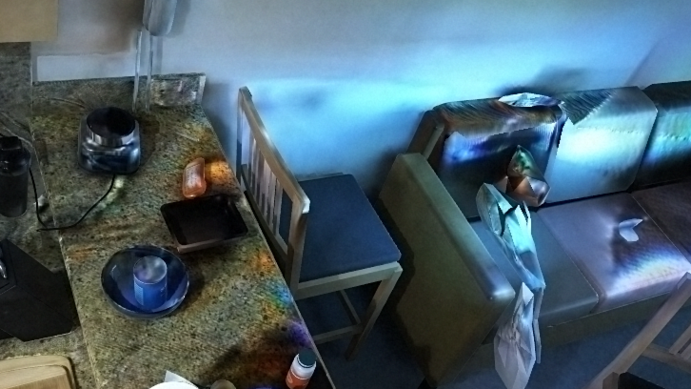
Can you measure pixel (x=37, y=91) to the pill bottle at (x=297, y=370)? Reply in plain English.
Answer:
My estimate is 1.01m.
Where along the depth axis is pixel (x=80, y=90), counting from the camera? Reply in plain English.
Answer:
Roughly 2.02m from the viewpoint.
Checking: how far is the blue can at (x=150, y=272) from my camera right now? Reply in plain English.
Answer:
Somewhere near 1.64m.
